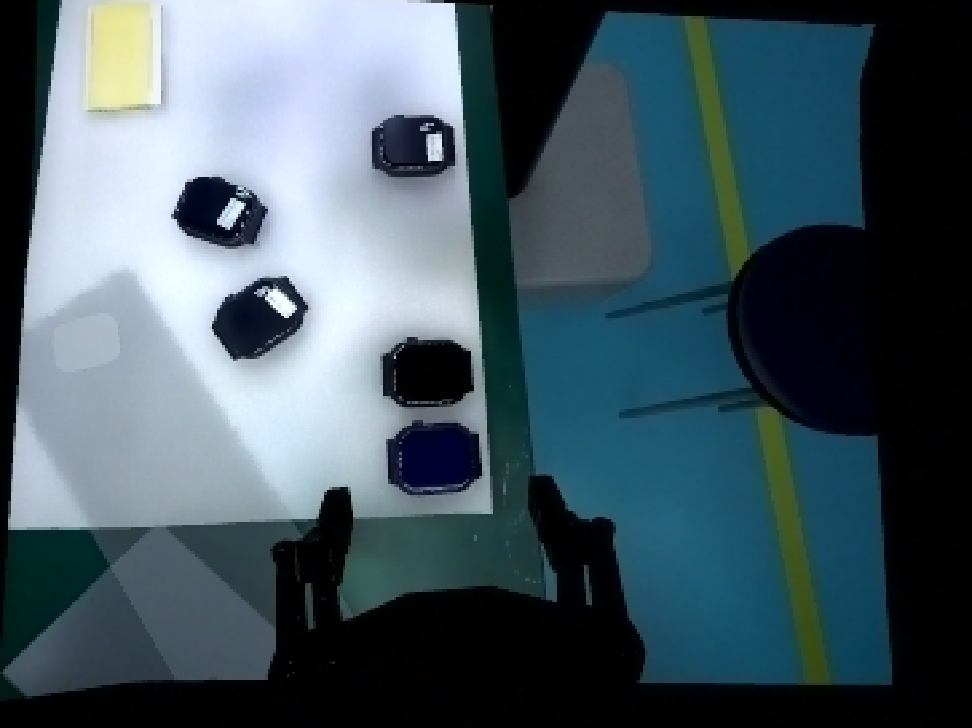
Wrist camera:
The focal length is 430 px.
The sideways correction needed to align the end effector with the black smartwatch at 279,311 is 0.092 m to the left.
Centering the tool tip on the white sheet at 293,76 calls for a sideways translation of 0.093 m to the left.
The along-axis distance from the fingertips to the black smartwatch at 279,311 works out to 0.117 m.
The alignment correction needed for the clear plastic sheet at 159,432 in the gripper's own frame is 0.168 m to the left and 0.028 m down.
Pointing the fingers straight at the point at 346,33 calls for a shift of 0.055 m to the left and 0.217 m up.
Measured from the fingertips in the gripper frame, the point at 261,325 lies 0.103 m to the left, 0.034 m up and 0.114 m forward.
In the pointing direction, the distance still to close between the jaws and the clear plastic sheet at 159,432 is 0.093 m.
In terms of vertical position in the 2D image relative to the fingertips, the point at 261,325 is further up.
